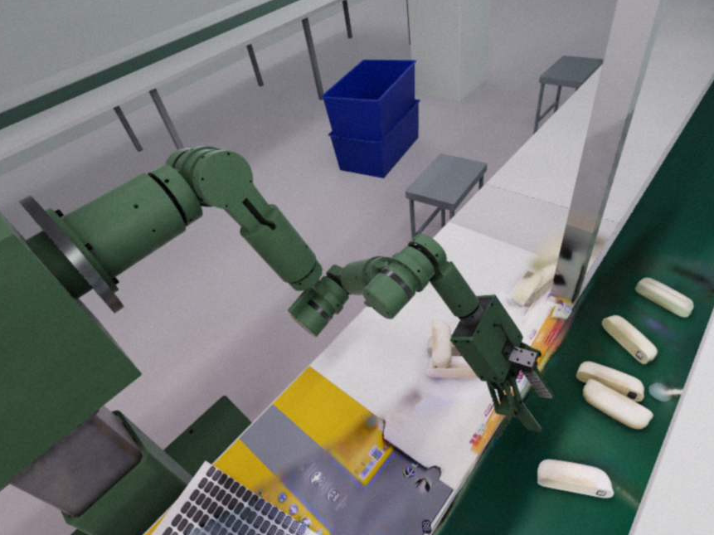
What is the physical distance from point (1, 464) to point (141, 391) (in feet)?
4.845

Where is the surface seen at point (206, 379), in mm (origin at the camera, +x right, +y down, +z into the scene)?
(-669, 493, 1894)

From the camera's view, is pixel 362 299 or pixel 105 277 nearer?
pixel 105 277

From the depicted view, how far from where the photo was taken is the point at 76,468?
2.155ft

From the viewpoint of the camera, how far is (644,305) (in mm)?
960

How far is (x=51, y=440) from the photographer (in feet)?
1.912

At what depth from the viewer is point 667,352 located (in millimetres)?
876

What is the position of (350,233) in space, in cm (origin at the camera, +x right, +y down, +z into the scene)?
(-3.9, -19.8, 244.5)

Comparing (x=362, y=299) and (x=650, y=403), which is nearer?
(x=650, y=403)

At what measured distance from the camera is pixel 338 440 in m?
0.845

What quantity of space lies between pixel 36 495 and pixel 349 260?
1.752m

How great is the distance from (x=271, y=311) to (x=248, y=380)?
0.377 m

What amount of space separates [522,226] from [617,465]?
62.9 centimetres

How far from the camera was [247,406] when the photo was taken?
1.770 meters

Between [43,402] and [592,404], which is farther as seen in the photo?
[592,404]

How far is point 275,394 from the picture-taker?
5.874 ft

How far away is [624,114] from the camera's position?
647 mm

